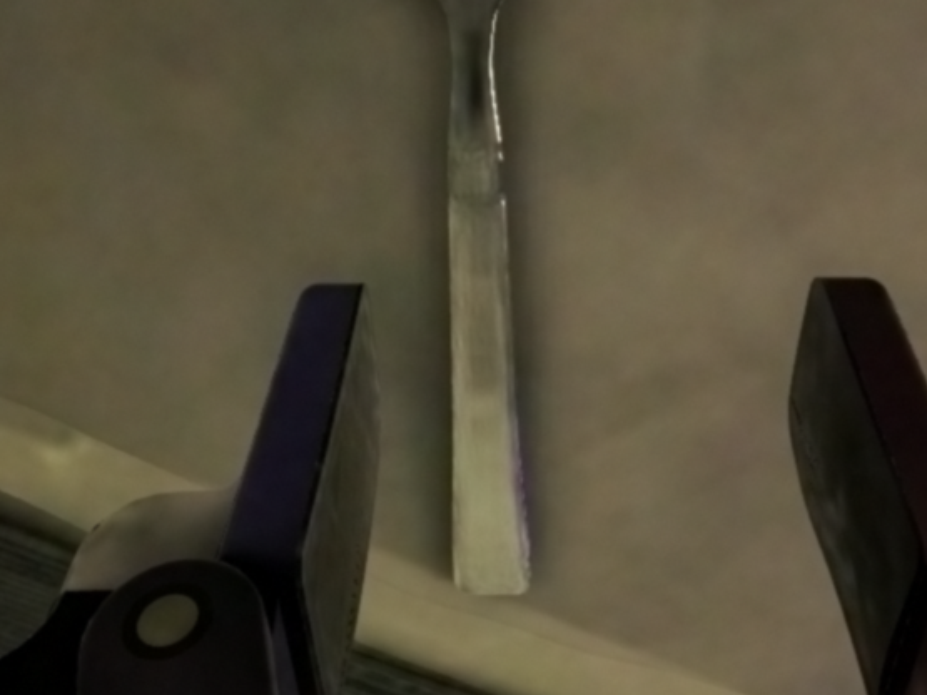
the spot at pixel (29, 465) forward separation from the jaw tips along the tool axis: 1.9 inches
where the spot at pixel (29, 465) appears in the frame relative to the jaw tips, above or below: Below
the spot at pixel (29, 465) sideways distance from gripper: Left: 4.1 inches
